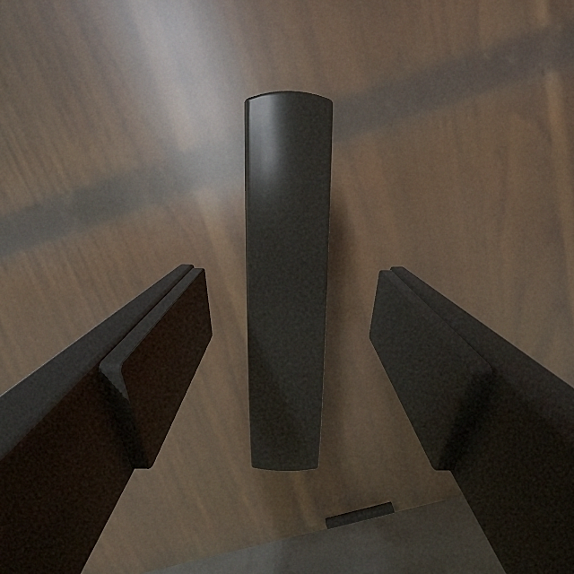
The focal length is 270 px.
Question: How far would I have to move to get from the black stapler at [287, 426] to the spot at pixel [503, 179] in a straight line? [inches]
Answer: approx. 6.1 in

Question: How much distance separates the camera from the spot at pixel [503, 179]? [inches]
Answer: approx. 5.2 in

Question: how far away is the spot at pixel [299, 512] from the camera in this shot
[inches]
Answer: approx. 6.6 in

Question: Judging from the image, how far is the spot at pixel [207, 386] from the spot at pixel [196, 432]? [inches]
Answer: approx. 1.2 in

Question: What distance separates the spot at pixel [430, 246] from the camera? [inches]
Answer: approx. 5.4 in

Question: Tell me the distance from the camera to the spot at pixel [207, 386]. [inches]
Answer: approx. 6.0 in

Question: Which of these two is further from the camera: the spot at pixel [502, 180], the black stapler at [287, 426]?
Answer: the spot at pixel [502, 180]

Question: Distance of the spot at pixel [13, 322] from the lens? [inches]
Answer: approx. 5.7 in

